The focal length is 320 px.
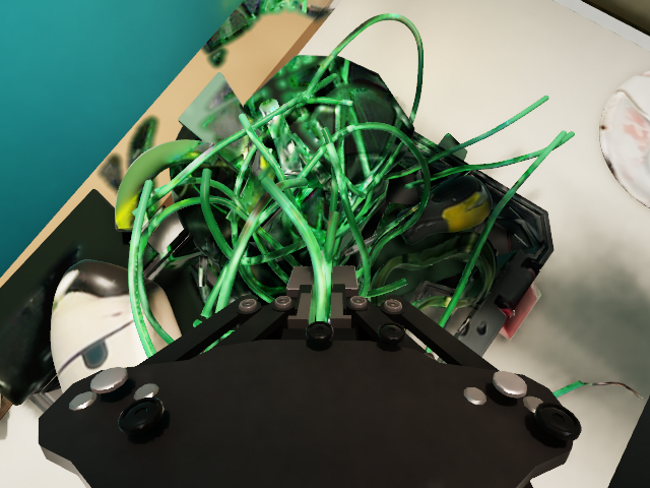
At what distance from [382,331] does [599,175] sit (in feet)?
0.973

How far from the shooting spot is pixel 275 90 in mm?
205

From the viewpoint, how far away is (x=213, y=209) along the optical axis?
0.693 feet

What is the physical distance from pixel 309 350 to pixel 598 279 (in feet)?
0.909

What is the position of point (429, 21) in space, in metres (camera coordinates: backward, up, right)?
(-0.288, 0.203, 0.096)

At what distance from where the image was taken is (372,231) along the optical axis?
0.249 m

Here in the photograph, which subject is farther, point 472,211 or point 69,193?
point 69,193

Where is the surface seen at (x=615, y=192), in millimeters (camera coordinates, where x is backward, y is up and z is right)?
(-253, 42, 240)

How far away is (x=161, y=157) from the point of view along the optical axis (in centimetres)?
19.4

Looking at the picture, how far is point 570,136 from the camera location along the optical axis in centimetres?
19.3

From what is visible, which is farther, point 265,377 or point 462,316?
point 462,316

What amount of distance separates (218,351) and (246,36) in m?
0.289

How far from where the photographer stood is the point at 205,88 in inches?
8.33

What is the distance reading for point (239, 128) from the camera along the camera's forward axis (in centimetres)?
20.5

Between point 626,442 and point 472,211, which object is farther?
point 626,442

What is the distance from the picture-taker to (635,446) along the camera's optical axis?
0.867 m

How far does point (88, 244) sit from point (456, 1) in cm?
36.2
